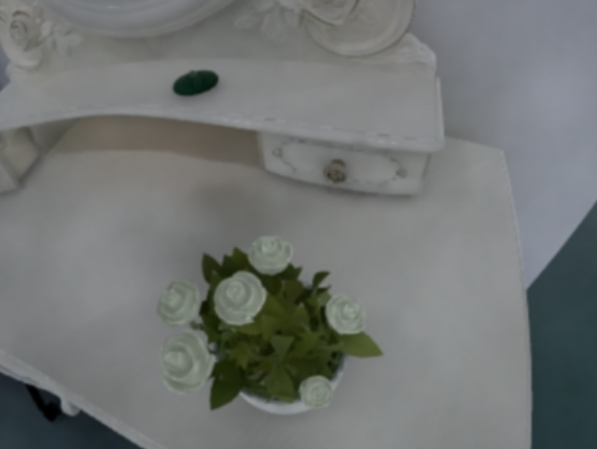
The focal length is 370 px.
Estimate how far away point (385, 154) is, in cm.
34.9
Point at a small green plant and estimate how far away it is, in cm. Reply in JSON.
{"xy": [244, 319], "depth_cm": 17.1}
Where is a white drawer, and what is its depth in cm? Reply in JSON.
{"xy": [19, 149], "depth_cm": 39.9}
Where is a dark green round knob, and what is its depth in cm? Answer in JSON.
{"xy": [194, 77], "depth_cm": 34.3}
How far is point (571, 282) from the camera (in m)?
1.257
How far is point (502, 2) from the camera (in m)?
0.324
